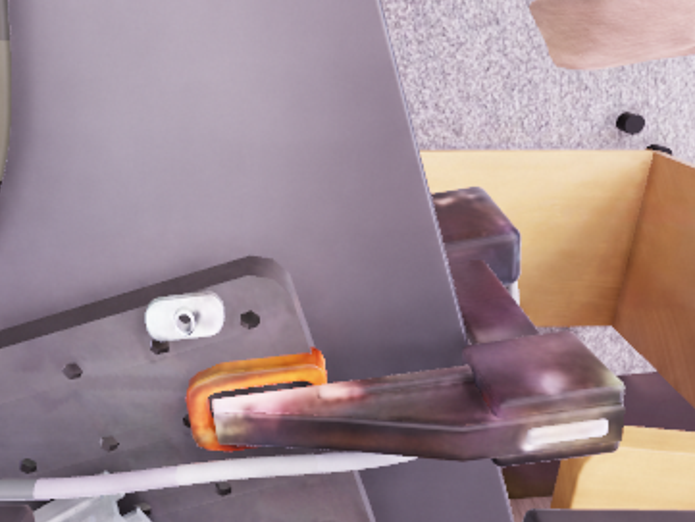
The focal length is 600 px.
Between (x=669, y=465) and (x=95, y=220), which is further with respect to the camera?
(x=669, y=465)

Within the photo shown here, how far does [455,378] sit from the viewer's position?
155mm

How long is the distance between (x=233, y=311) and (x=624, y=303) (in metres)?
1.03

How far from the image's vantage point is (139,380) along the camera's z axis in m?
0.16

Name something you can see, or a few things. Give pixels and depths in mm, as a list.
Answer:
- clamp (491, 405): 143 mm

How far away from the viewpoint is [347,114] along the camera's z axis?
149 mm

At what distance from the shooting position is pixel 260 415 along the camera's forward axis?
0.502 ft

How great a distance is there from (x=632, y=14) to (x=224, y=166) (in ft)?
0.80

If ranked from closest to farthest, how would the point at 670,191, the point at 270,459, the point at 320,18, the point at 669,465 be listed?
the point at 320,18 < the point at 270,459 < the point at 669,465 < the point at 670,191

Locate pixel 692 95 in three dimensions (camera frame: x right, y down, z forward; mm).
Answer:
(533, -264, 982)

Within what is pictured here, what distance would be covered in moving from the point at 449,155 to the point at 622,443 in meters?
0.64

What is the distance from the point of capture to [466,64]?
921 mm

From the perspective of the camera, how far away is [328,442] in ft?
0.50

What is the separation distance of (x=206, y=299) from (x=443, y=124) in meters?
0.86

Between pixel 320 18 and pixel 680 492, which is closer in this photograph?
pixel 320 18

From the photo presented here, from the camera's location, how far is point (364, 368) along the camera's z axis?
182 millimetres

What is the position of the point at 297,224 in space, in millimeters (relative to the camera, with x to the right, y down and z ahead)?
(-14, -10, 160)

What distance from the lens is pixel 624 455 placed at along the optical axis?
1.161ft
